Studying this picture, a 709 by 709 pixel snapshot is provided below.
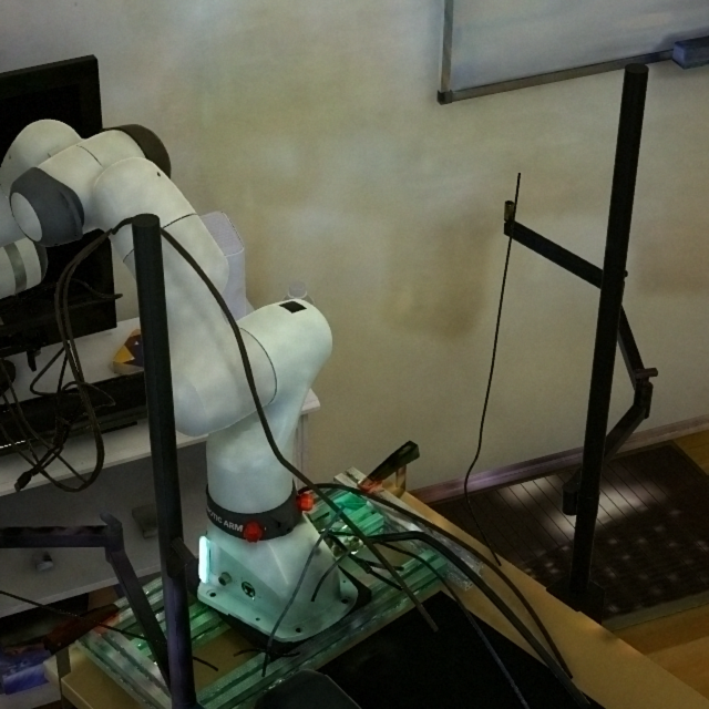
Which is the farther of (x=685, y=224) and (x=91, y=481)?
(x=685, y=224)

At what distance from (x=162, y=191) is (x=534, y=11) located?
1.213m

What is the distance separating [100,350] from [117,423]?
241mm

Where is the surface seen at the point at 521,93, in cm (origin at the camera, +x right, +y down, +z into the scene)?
(31.3, -49.0, 321.4)

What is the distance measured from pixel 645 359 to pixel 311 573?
1.689 m

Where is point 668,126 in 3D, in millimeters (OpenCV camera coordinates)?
(623, -452, 3398)

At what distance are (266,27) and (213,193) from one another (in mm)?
323

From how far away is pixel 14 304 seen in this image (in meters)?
2.607

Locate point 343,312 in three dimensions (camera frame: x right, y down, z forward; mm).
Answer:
(-21, -81, 3339)

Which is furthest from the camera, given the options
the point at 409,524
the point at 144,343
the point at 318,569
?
the point at 409,524

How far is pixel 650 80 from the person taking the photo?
130.56 inches

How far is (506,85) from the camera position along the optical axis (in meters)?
3.163

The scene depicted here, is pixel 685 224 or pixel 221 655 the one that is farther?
pixel 685 224

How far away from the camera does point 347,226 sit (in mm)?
3228

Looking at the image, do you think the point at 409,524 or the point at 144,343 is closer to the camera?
the point at 144,343

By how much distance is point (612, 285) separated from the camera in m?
2.071

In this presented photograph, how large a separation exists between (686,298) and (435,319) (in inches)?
23.72

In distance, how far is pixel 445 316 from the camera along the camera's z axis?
3.445 meters

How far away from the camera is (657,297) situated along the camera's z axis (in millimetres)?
3646

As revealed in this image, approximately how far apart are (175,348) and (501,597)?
24.02 inches

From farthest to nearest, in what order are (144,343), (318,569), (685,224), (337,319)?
(685,224)
(337,319)
(318,569)
(144,343)

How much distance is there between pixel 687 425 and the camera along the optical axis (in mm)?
3899

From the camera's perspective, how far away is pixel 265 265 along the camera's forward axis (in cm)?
320.4
